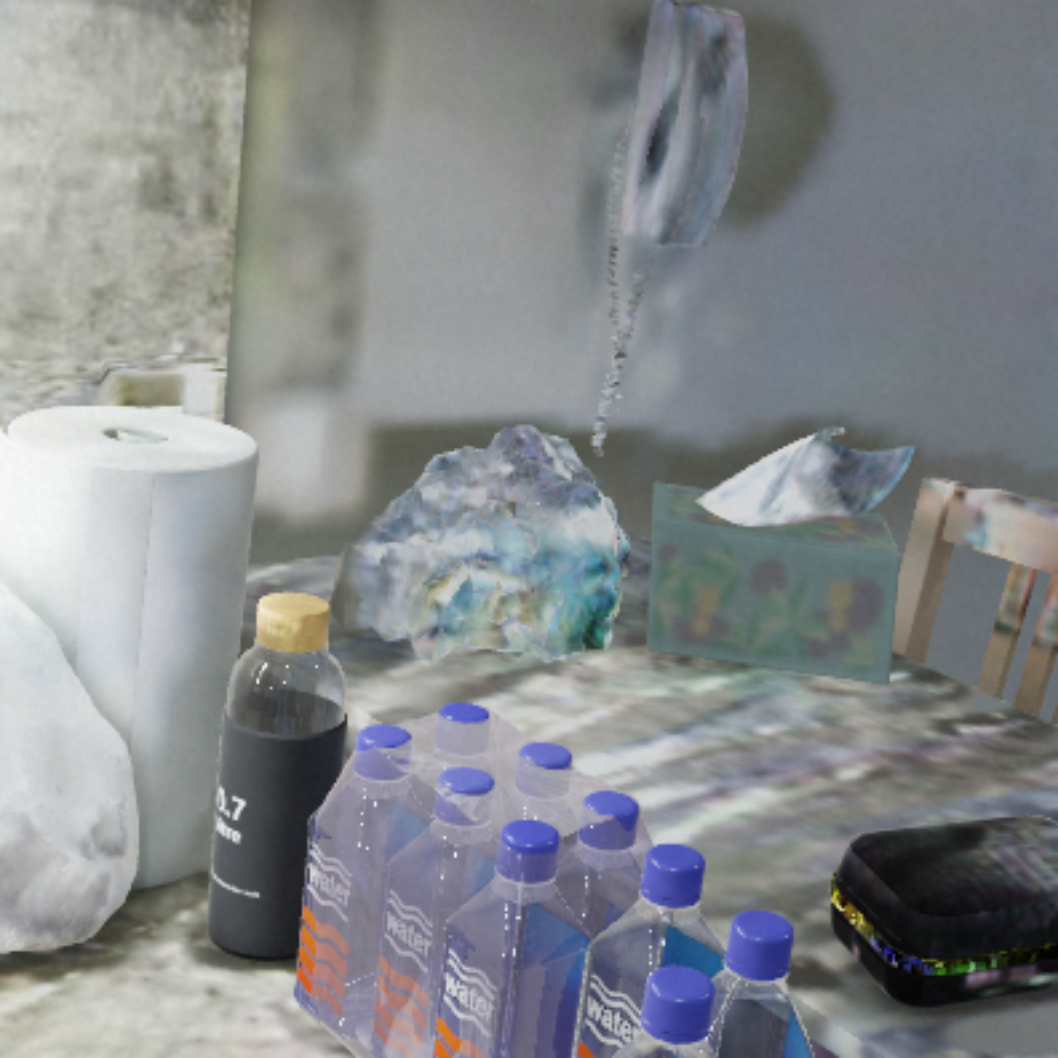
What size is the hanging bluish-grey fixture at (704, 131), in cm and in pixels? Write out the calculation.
Actual span ≈ 20.5 cm
Endpoints: (686, 248), (724, 8)
Span in the image = sqrt((724 - 686)^2 + (248 - 8)^2) = 243 px
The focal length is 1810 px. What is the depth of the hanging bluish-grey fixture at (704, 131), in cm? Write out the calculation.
Distance from the camera = focal length * actual span / span in the image = 1810 * 20.5 / 243 = 152.7 cm
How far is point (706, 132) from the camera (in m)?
1.537
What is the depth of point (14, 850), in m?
1.035
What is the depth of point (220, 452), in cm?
115.5
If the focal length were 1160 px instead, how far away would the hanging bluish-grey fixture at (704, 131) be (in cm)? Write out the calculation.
Distance from the camera = focal length * actual span / span in the image = 1160 * 20.5 / 243 = 97.9 cm
